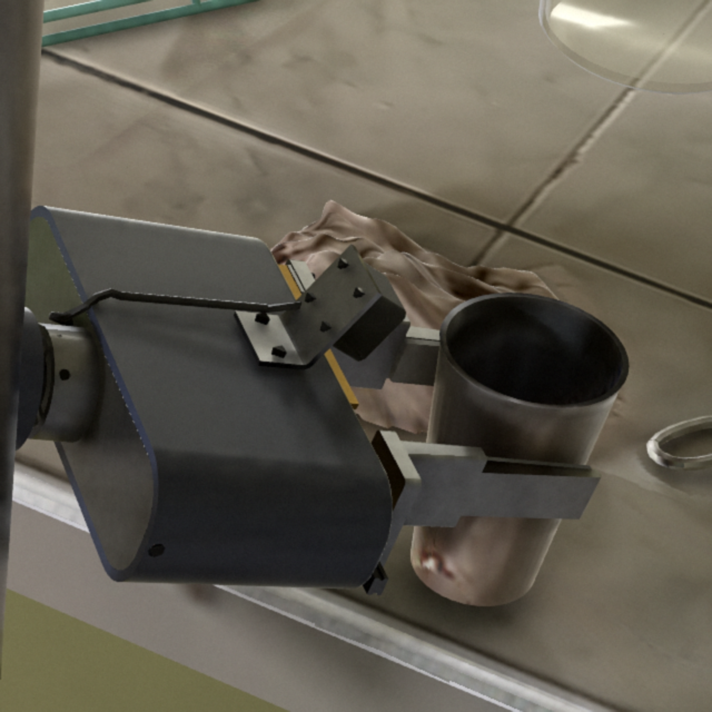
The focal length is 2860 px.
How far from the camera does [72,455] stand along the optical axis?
0.92 m

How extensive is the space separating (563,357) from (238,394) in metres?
0.15

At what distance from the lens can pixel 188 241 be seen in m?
0.97

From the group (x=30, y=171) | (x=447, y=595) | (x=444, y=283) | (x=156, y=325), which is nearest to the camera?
(x=30, y=171)

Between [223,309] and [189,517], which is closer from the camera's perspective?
[189,517]

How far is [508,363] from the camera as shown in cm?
101.8

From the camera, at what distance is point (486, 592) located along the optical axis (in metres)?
1.02

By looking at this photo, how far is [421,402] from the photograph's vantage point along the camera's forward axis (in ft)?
3.66

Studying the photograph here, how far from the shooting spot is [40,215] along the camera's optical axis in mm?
963

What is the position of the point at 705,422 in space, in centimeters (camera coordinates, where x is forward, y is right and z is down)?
(114.0, 13.9, 2.6)

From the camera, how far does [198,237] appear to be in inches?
38.55

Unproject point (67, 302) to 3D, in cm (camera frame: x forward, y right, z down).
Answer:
(93.5, -9.4, -1.8)

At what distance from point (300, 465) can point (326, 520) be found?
1.9cm

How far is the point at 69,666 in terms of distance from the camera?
1344 mm

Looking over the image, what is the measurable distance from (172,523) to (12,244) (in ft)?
0.71

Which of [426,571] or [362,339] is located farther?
[426,571]

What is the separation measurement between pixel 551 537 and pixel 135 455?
19.8cm

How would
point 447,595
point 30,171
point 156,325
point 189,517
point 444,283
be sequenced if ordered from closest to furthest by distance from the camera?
point 30,171, point 189,517, point 156,325, point 447,595, point 444,283

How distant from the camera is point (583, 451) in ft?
3.22

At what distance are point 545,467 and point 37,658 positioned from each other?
453 millimetres

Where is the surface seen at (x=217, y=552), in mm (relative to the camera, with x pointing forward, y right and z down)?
(875, -42, 60)

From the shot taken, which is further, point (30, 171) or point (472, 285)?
point (472, 285)

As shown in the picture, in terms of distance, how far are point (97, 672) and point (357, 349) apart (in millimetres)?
443
